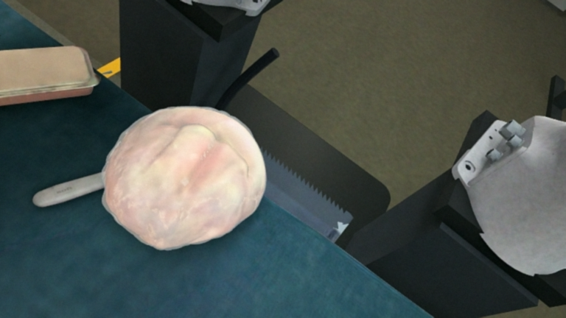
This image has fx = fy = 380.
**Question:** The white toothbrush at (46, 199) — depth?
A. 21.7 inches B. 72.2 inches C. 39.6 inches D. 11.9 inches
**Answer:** D

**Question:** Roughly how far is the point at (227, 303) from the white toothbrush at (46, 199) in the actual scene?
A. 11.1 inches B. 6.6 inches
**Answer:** B

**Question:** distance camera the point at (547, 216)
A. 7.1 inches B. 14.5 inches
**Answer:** B

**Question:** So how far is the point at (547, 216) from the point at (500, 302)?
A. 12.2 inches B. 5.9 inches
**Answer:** B

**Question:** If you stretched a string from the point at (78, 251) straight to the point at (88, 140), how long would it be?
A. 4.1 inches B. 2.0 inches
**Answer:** A

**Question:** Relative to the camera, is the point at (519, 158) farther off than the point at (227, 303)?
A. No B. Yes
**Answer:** B

